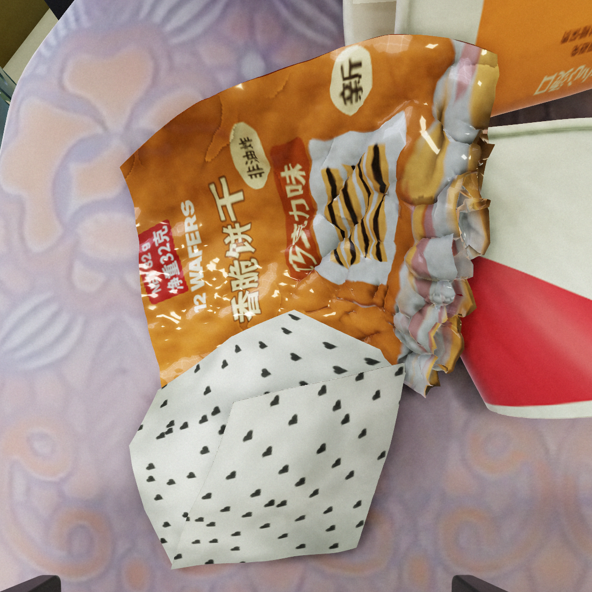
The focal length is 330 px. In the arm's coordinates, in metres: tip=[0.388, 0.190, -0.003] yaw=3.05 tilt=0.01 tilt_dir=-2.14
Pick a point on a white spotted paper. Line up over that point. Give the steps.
White spotted paper: at (270, 456)
Spot straight below the gripper: (261, 514)
Error right in the image: about 0.003 m
Error up in the image: about 0.020 m
Image right, in the arm's axes = (cos(yaw), sin(yaw)) = (cos(3.05), sin(3.05)) = (-0.996, 0.091)
Image up, in the arm's axes = (-sin(yaw), cos(yaw)) = (-0.091, -0.996)
Move = error right * image right + error up * image up = 0.003 * (-0.996, 0.091) + 0.020 * (-0.091, -0.996) = (-0.005, -0.020) m
Target = tip + move = (0.388, 0.190) + (-0.005, -0.020) = (0.383, 0.170) m
Length of the move = sqrt((-0.005)^2 + (-0.020)^2) = 0.021 m
Lined up before the move (within 0.02 m)? 0.021 >= 0.02, so no
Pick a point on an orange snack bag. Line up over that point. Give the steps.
Orange snack bag: at (377, 257)
Spot straight below the gripper: (261, 514)
Error right in the image: about 0.033 m
Error up in the image: about 0.077 m
Image right, in the arm's axes = (cos(yaw), sin(yaw)) = (cos(3.05), sin(3.05)) = (-0.996, 0.091)
Image up, in the arm's axes = (-sin(yaw), cos(yaw)) = (-0.091, -0.996)
Move = error right * image right + error up * image up = 0.033 * (-0.996, 0.091) + 0.077 * (-0.091, -0.996) = (-0.040, -0.074) m
Target = tip + move = (0.388, 0.190) + (-0.040, -0.074) = (0.348, 0.116) m
Length of the move = sqrt((-0.040)^2 + (-0.074)^2) = 0.084 m
Lined up before the move (within 0.02 m)? 0.084 >= 0.02, so no
